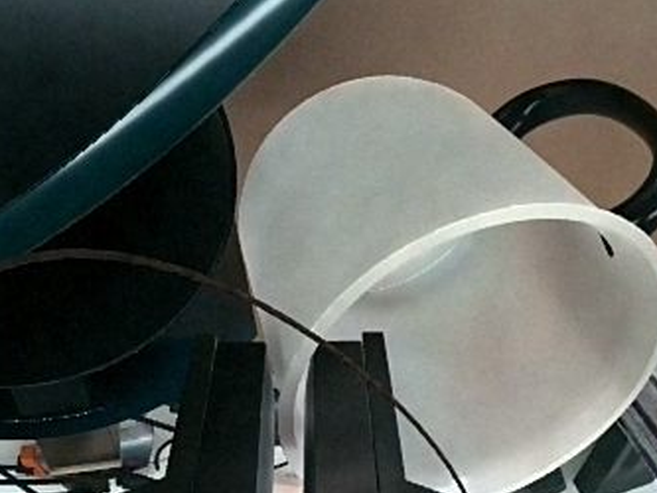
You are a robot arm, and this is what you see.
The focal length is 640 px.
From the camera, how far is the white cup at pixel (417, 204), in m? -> About 0.119 meters
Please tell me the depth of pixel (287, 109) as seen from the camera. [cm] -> About 35.5 centimeters
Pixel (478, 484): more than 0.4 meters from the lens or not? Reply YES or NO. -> NO
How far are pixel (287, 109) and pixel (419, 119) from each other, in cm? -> About 21.8 centimeters
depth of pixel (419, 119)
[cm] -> About 14.7 centimeters
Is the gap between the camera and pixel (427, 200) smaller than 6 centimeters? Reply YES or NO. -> NO
